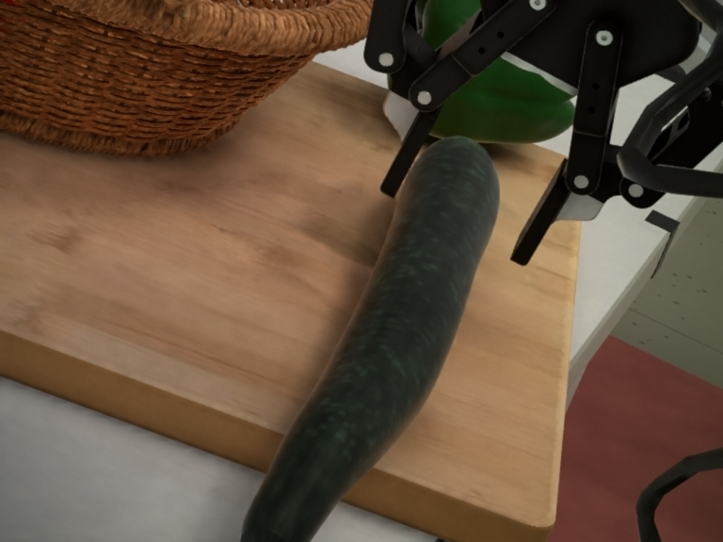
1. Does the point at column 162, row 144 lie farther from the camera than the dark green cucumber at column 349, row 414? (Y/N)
Y
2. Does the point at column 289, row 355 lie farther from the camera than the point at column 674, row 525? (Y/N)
N
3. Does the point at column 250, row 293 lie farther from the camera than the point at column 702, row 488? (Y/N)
N
